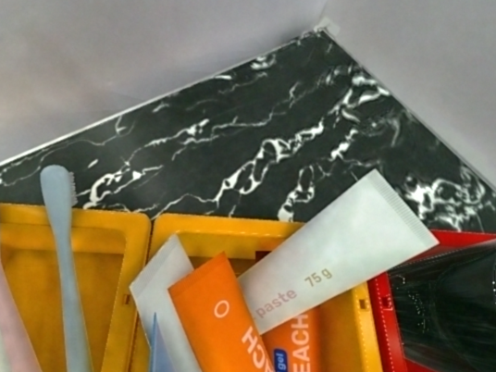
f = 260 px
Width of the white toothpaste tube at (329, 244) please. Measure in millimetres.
41 millimetres

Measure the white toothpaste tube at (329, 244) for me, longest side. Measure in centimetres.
9.5 centimetres

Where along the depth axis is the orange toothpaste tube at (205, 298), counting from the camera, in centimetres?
12.3 centimetres

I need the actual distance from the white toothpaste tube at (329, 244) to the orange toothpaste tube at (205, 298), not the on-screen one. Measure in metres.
0.065 metres

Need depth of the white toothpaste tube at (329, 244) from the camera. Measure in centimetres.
12.4 centimetres

